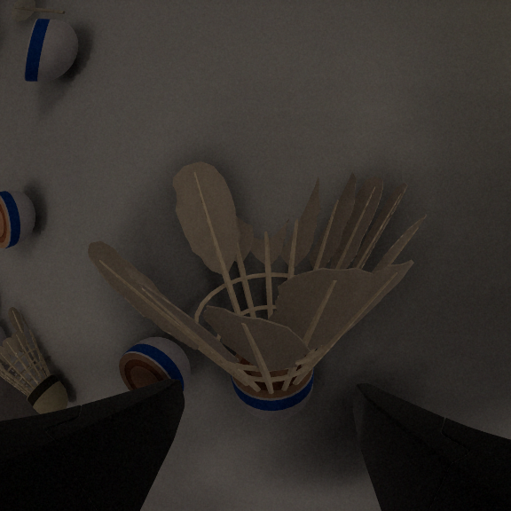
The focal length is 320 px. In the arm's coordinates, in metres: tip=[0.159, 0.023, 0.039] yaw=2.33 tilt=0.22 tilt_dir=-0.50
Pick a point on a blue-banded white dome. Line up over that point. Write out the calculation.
Blue-banded white dome: pixel (51, 51)
Going straight down, the gripper lands at: (283, 354)
Error right in the image ~ -0.084 m
Error up in the image ~ 0.116 m
Image right, in the arm's axes = (cos(yaw), sin(yaw)) = (cos(2.33), sin(2.33)) = (-0.688, 0.725)
Image up, in the arm's axes = (-sin(yaw), cos(yaw)) = (-0.725, -0.688)
Move = error right * image right + error up * image up = -0.084 * (-0.688, 0.725) + 0.116 * (-0.725, -0.688) = (-0.026, -0.141) m
Goal = tip + move = (0.159, 0.023) + (-0.026, -0.141) = (0.133, -0.118) m
Distance to move = sqrt((-0.026)**2 + (-0.141)**2) = 0.143 m
Lined up before moving (within 0.02 m)? 0.143 >= 0.02, so no
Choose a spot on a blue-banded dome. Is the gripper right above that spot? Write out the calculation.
Blue-banded dome: pixel (8, 207)
Going straight down, the gripper lands at: (283, 354)
Error right in the image ~ -0.120 m
Error up in the image ~ 0.057 m
Image right, in the arm's axes = (cos(yaw), sin(yaw)) = (cos(2.33), sin(2.33)) = (-0.688, 0.725)
Image up, in the arm's axes = (-sin(yaw), cos(yaw)) = (-0.725, -0.688)
Move = error right * image right + error up * image up = -0.120 * (-0.688, 0.725) + 0.057 * (-0.725, -0.688) = (0.041, -0.126) m
Goal = tip + move = (0.159, 0.023) + (0.041, -0.126) = (0.200, -0.103) m
Distance to move = sqrt(0.041**2 + (-0.126)**2) = 0.133 m
Lined up (within 0.02 m)? 0.133 >= 0.02, so no
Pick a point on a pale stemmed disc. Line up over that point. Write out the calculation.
Pale stemmed disc: pixel (27, 10)
Going straight down, the gripper lands at: (283, 354)
Error right in the image ~ -0.139 m
Error up in the image ~ 0.163 m
Image right, in the arm's axes = (cos(yaw), sin(yaw)) = (cos(2.33), sin(2.33)) = (-0.688, 0.725)
Image up, in the arm's axes = (-sin(yaw), cos(yaw)) = (-0.725, -0.688)
Move = error right * image right + error up * image up = -0.139 * (-0.688, 0.725) + 0.163 * (-0.725, -0.688) = (-0.023, -0.213) m
Goal = tip + move = (0.159, 0.023) + (-0.023, -0.213) = (0.136, -0.190) m
Distance to move = sqrt((-0.023)**2 + (-0.213)**2) = 0.214 m
Lined up before moving (within 0.02 m)? 0.214 >= 0.02, so no
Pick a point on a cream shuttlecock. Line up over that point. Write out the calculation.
Cream shuttlecock: pixel (48, 388)
Going straight down, the gripper lands at: (283, 354)
Error right in the image ~ -0.142 m
Error up in the image ~ -0.050 m
Image right, in the arm's axes = (cos(yaw), sin(yaw)) = (cos(2.33), sin(2.33)) = (-0.688, 0.725)
Image up, in the arm's axes = (-sin(yaw), cos(yaw)) = (-0.725, -0.688)
Move = error right * image right + error up * image up = -0.142 * (-0.688, 0.725) + (-0.050) * (-0.725, -0.688) = (0.134, -0.069) m
Goal = tip + move = (0.159, 0.023) + (0.134, -0.069) = (0.293, -0.046) m
Distance to move = sqrt(0.134**2 + (-0.069)**2) = 0.151 m
Lined up before moving (within 0.02 m)? 0.151 >= 0.02, so no
